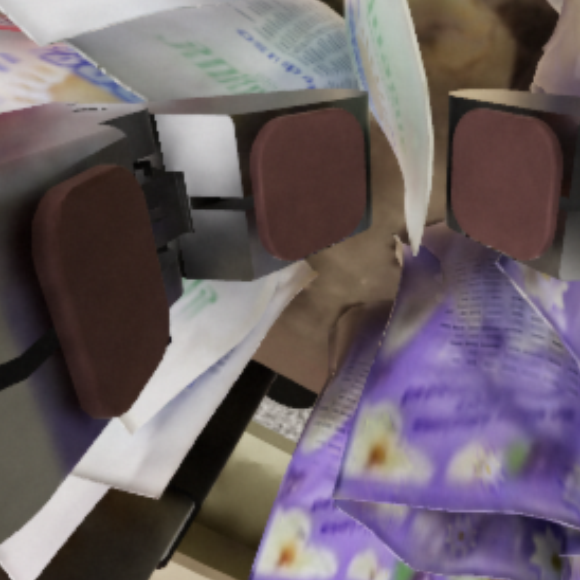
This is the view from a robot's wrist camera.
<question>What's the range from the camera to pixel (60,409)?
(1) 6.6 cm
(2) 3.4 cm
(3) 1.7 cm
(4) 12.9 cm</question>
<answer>1</answer>
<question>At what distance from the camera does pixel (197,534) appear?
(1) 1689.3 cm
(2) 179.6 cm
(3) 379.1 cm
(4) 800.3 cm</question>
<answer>2</answer>
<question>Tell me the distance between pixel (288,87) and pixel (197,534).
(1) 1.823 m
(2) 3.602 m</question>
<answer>1</answer>
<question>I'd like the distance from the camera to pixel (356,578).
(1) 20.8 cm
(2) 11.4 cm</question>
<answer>1</answer>
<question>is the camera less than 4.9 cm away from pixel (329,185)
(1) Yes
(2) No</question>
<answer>2</answer>
